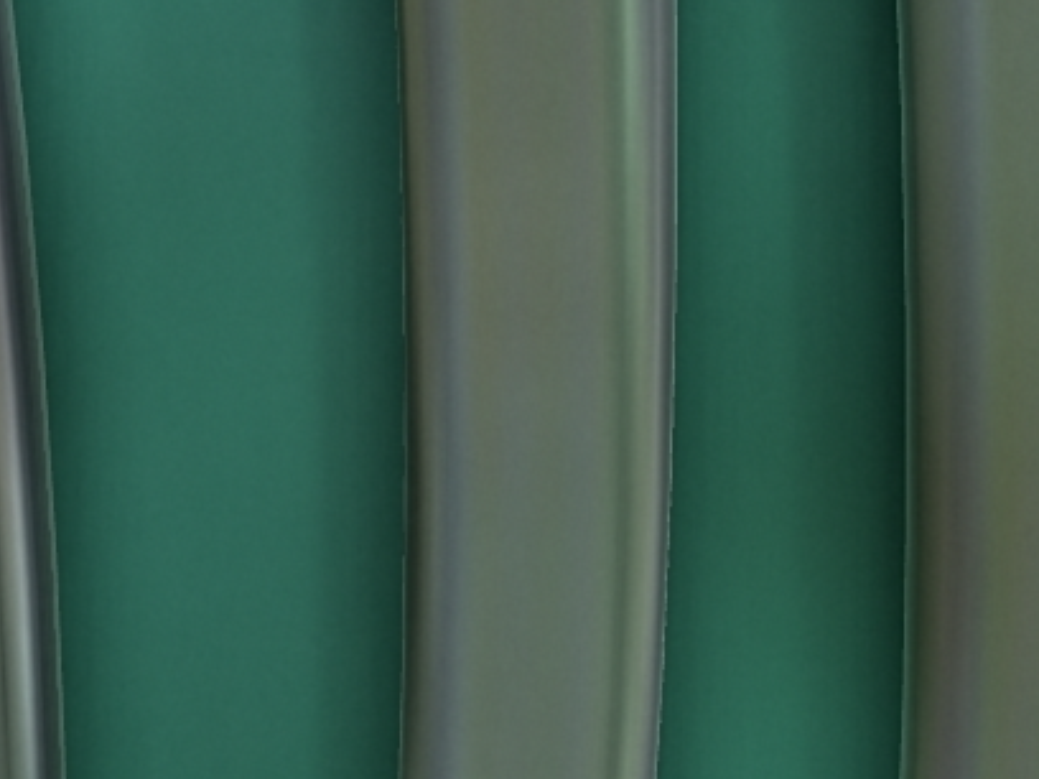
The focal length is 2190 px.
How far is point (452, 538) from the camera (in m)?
0.23
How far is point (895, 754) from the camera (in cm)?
25.0
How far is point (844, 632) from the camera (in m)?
0.25
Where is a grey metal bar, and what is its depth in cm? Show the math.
Pixel: (564, 67)
Edge pixels: (397, 98), (677, 93)
Apparent size = √((677 - 397)² + (98 - 93)²) = 280 px
Physical size ≈ 2.8 cm
Distance = focal length × physical size / apparent size = 2190 × 2.8 / 280 = 21.9 cm
